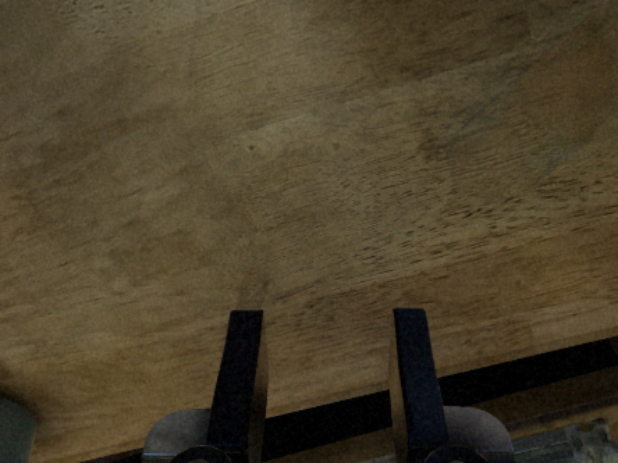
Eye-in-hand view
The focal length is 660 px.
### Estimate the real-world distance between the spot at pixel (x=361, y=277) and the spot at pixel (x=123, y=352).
About 6.8 in

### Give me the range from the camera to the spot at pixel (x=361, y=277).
About 16.5 in

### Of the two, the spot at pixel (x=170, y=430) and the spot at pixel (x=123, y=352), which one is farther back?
The spot at pixel (x=123, y=352)

